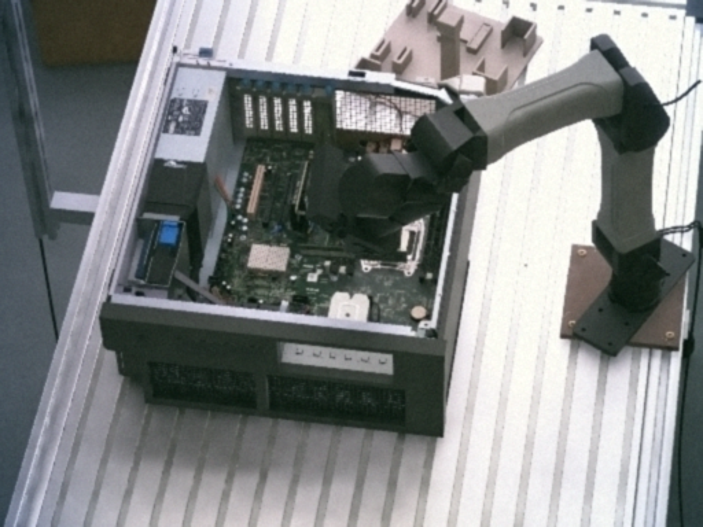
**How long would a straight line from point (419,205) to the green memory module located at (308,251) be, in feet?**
Somewhere around 0.8 feet.

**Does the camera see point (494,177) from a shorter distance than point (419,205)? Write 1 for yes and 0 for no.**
0

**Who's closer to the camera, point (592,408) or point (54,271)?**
point (592,408)

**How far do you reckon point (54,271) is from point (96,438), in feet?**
My estimate is 4.1 feet.

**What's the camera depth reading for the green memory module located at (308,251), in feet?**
Approximately 10.0 feet.

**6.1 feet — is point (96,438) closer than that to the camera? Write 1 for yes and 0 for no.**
0

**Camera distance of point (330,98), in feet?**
That's 10.9 feet.

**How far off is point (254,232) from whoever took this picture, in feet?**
I'd say 10.9 feet.

